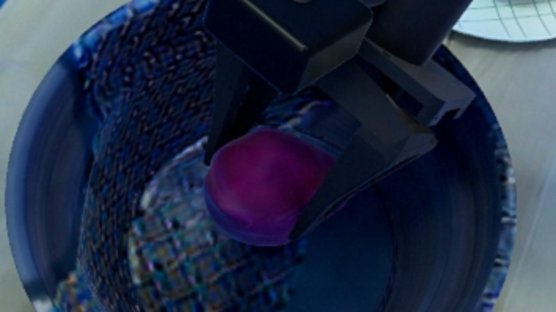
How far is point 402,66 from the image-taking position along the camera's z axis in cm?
32.9

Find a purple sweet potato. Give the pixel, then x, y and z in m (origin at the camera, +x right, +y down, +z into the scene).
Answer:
(256,212), at (-0.009, 0.025, 0.361)

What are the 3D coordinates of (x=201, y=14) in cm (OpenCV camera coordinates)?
(-4.0, -7.5, 44.0)

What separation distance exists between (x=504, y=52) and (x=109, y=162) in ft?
1.04

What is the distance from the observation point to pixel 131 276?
454 mm

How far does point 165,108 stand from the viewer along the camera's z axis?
46.7cm

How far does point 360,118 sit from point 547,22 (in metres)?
0.34

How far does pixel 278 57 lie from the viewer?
264 mm

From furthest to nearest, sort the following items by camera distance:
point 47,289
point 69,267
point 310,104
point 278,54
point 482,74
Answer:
point 482,74 → point 310,104 → point 69,267 → point 47,289 → point 278,54

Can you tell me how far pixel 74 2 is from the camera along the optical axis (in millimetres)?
613

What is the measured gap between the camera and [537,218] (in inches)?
21.63

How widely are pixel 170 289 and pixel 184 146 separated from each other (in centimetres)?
8.5

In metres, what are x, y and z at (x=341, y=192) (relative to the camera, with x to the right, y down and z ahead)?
(0.027, 0.015, 0.351)

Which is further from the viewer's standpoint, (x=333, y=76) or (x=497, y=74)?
(x=497, y=74)

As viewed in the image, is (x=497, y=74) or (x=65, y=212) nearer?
(x=65, y=212)

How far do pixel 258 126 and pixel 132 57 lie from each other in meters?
0.09

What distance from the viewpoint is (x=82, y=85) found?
415mm

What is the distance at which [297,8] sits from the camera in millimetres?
269
